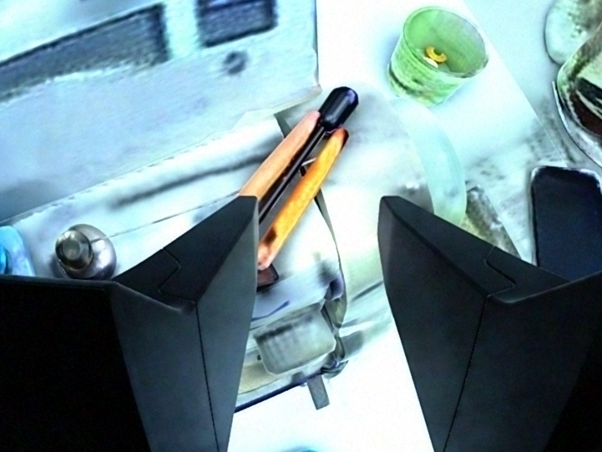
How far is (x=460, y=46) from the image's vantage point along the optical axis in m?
0.446

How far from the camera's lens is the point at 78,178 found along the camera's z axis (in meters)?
0.187

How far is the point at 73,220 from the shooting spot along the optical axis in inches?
7.78

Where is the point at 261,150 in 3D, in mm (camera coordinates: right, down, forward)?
(-16, -31, 212)

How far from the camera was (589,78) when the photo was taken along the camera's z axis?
416mm

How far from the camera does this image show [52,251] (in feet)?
0.640

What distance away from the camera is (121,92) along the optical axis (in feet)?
0.561

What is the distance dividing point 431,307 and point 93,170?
14.9 centimetres

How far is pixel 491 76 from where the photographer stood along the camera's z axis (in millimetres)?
476

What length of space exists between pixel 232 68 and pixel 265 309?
10.0 cm

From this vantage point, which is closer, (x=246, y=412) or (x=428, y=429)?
(x=428, y=429)

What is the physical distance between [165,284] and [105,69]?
0.126 metres

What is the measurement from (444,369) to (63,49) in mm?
150

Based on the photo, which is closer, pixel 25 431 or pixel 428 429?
pixel 25 431

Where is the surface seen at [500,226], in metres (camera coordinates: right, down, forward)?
(0.176, 0.003, 0.435)

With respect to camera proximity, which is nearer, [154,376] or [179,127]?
[154,376]

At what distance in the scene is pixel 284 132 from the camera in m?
0.226
